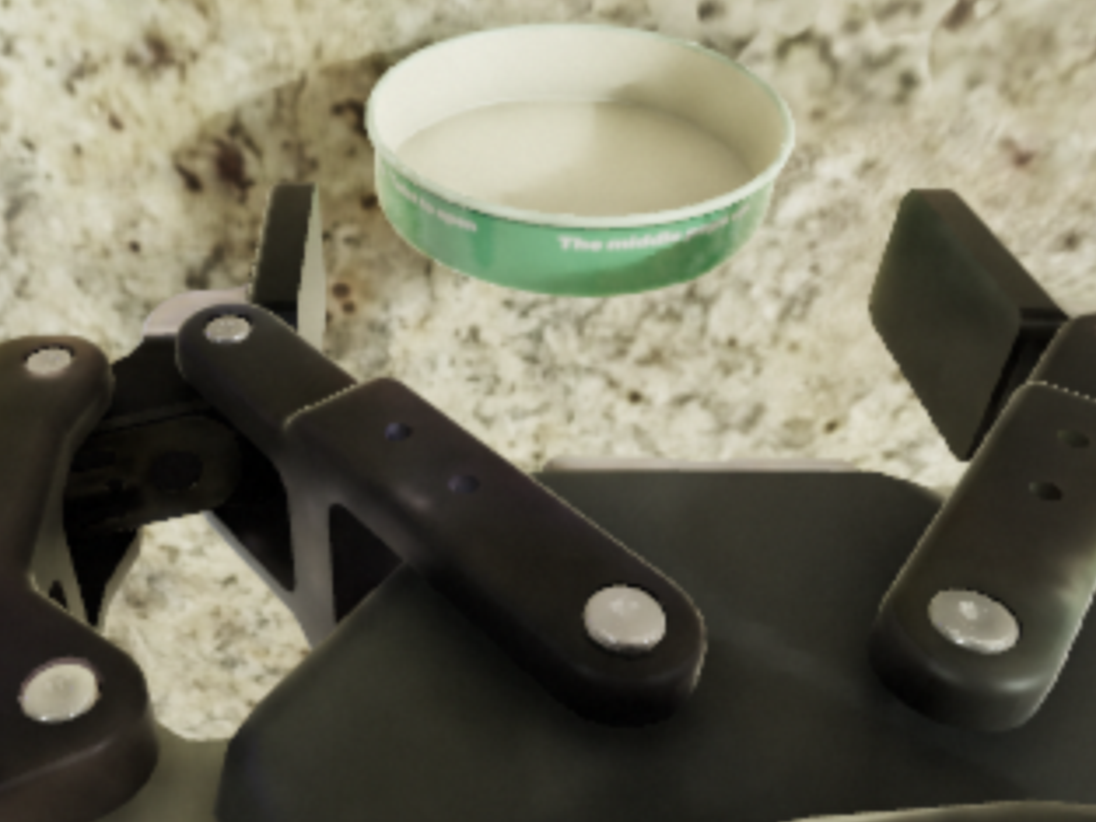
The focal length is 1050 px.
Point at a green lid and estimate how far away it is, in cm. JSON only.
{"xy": [512, 131], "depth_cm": 20.9}
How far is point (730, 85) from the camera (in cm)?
19.7
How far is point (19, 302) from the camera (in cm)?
25.2
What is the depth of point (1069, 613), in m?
0.076
